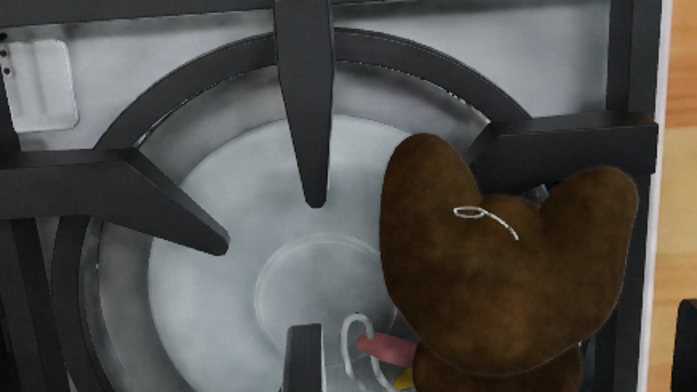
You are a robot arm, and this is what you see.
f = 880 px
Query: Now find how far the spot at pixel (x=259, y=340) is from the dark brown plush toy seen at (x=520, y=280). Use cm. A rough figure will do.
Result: 7 cm.
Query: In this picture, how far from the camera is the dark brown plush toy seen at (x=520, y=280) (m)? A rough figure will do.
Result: 0.15 m.
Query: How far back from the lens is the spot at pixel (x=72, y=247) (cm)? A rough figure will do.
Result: 18 cm.
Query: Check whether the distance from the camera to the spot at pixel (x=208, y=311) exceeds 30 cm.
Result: No.
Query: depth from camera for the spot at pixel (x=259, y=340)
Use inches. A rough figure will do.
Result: 8 in.
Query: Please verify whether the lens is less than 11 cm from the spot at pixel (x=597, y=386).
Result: No.
